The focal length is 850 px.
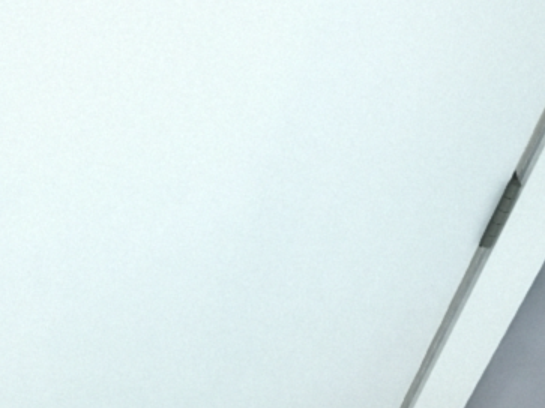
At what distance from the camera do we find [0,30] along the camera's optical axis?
0.721 meters

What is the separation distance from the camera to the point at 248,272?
94.6 cm

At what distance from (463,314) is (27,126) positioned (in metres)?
0.551

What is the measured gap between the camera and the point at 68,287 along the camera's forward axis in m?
0.919

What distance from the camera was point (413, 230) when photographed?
94.4 cm

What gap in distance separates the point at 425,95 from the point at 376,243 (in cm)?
19.1

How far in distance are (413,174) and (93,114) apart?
337 mm

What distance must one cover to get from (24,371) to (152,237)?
0.246m

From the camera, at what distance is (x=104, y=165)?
82.8 centimetres

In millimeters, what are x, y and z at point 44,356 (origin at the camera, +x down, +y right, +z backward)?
(175, -263, -979)

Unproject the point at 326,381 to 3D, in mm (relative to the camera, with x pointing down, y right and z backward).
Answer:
(218, 65, -1080)

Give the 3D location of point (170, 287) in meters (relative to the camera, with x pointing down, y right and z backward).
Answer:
(0.091, -0.113, -0.942)

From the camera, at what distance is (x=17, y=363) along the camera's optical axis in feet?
3.216

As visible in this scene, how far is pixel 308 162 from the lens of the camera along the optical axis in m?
0.865

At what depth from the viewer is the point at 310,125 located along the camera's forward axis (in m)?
0.836

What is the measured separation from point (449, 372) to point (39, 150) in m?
0.579

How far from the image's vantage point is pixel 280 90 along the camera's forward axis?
0.806m

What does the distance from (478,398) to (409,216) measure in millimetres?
307
